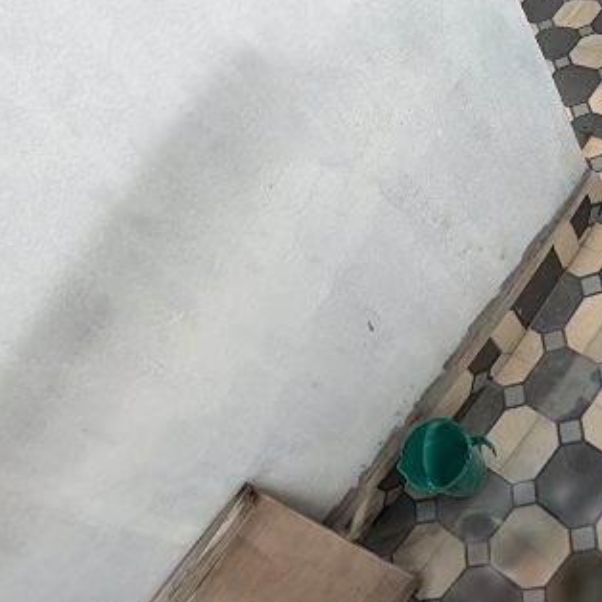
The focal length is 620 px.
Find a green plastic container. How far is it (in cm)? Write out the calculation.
Location: (449, 468)
Edges: (428, 492), (461, 425)
Apparent span = √((461 − 428)² + (492 − 425)²) = 75 px
True span ≈ 13.8 cm
Depth = focal length × true span / apparent span = 620 × 13.8 / 75 = 114.1 cm
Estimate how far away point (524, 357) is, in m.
1.271
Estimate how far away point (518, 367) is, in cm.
126.8
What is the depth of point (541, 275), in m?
1.258
